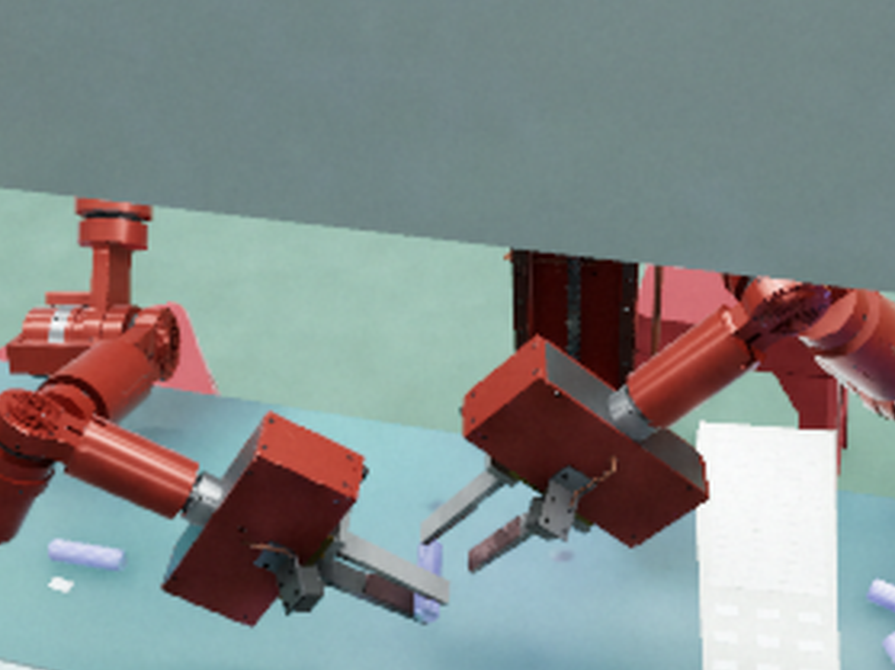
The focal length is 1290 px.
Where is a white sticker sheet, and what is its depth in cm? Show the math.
Pixel: (768, 514)
Edges: (699, 576), (836, 571)
Span in pixels = sqrt((836 - 699)**2 + (576 - 571)**2) = 137 px
Real span ~ 11.0 cm
Depth = focal length * real span / span in pixels = 1290 * 11.0 / 137 = 103.6 cm
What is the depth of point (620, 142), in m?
0.589
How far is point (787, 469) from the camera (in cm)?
112.6
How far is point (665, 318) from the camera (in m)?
1.738
